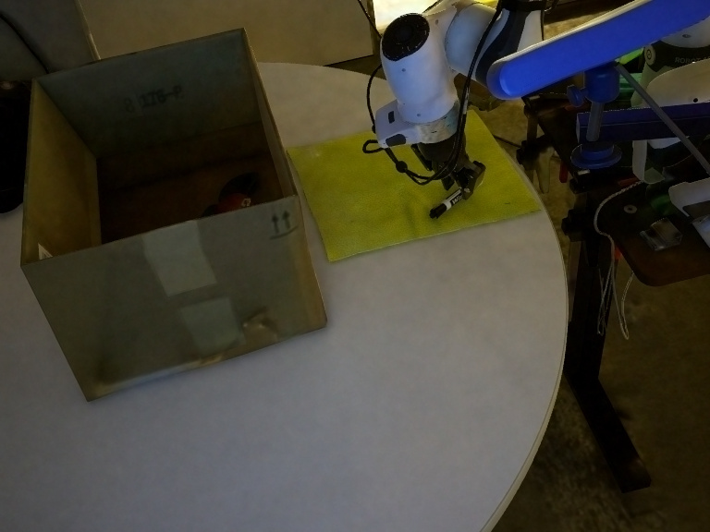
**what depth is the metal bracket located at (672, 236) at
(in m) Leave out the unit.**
1.1

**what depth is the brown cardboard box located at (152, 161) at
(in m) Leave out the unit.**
1.4

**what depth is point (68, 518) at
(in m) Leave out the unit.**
1.0

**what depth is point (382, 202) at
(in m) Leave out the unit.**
1.3

